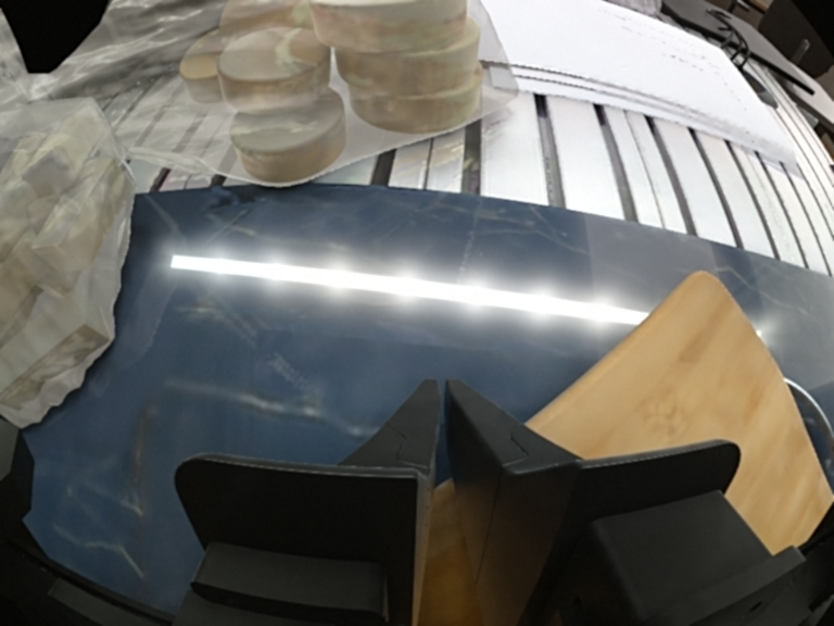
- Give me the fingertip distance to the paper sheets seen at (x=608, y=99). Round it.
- The separation between the fingertips and the paper sheets seen at (x=608, y=99) measures 0.22 m.
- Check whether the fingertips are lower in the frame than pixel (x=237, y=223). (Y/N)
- Y.
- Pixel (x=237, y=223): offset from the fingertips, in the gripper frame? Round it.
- The TCP reaches pixel (x=237, y=223) after a tool-frame translation of 0.08 m left, 0.05 m up and 0.06 m forward.
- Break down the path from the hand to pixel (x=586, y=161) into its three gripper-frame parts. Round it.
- Reaching pixel (x=586, y=161) means the fingers travel 0.08 m right, 0.08 m up and 0.09 m forward.
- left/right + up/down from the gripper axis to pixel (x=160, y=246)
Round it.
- The horizontal and vertical correction to target pixel (x=160, y=246) is 0.12 m left and 0.04 m up.
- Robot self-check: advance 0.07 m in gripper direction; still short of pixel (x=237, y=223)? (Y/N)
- N
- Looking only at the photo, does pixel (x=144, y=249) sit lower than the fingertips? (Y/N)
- N.
